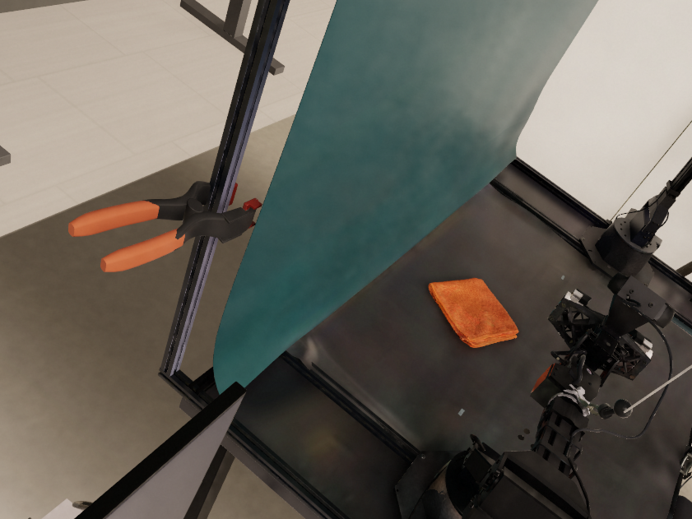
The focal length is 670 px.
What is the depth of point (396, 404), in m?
1.12
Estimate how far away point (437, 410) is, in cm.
115.0
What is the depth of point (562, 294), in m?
1.53
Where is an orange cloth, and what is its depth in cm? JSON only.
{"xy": [477, 317], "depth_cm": 133.7}
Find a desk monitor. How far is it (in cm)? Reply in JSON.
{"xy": [129, 507], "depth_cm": 53.6}
